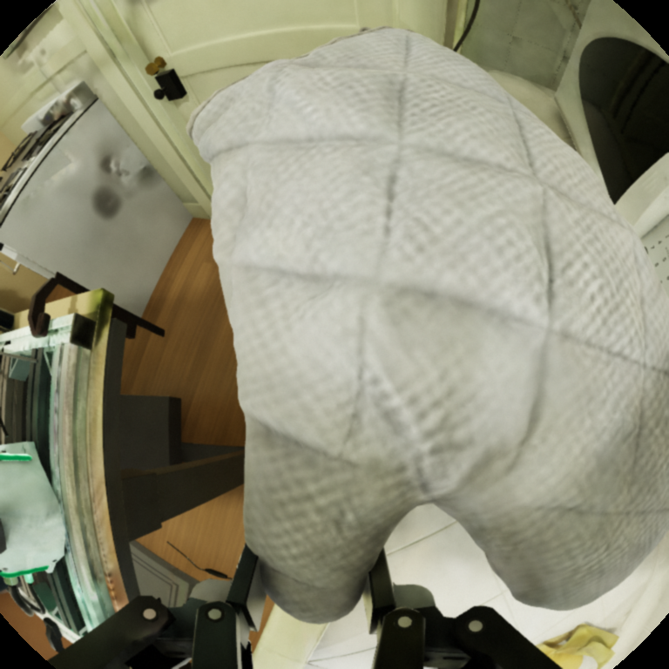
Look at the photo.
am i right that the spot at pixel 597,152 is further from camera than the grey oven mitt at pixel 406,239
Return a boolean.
true
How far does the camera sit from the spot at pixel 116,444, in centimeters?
about 31.0 cm
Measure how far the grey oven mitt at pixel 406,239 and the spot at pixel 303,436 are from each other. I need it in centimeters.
about 5.9 cm
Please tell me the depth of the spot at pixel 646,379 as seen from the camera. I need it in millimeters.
about 60 mm
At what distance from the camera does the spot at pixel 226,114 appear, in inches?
about 3.8 in
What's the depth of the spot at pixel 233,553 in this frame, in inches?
about 39.8 in
